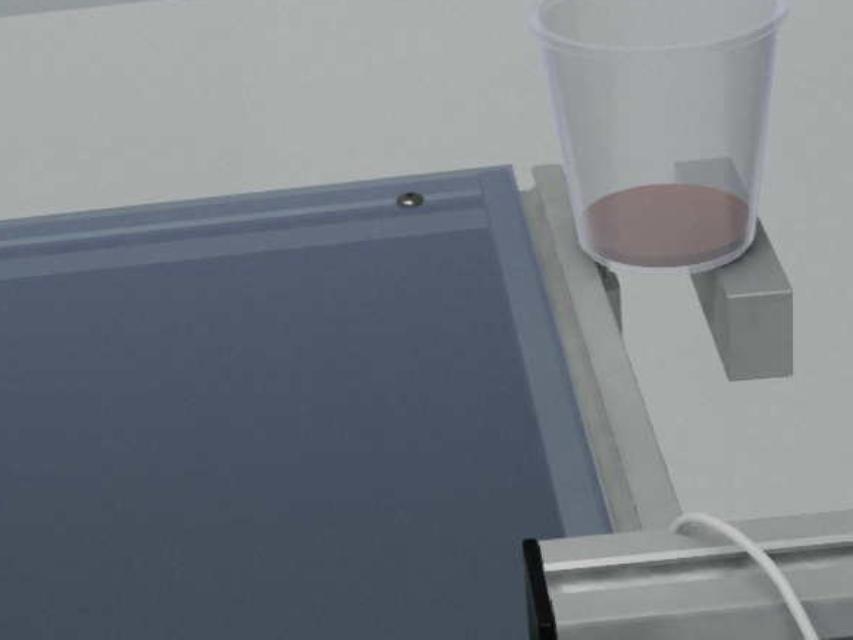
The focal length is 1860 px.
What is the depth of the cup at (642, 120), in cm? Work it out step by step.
Physical span ≈ 6.3 cm
Opposite edges: (555, 120), (767, 120)
Span in the image = 767 - 555 = 212 px
Distance from the camera = focal length * physical span / span in the image = 1860 * 6.3 / 212 = 55.3 cm
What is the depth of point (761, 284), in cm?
55.5
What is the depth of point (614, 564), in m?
0.383
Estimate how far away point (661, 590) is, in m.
0.372
